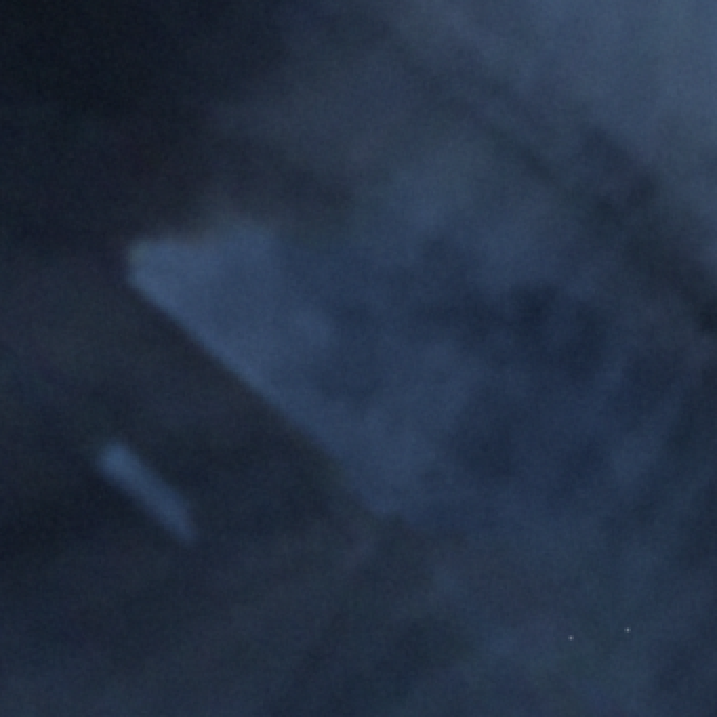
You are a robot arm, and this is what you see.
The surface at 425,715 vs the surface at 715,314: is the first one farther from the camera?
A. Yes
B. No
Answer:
B
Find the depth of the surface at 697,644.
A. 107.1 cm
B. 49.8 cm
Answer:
A
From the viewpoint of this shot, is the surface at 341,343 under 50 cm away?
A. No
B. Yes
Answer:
A
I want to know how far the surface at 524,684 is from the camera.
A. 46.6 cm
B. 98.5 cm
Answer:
B
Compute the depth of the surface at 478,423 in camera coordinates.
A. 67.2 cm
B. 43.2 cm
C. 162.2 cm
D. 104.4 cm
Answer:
D
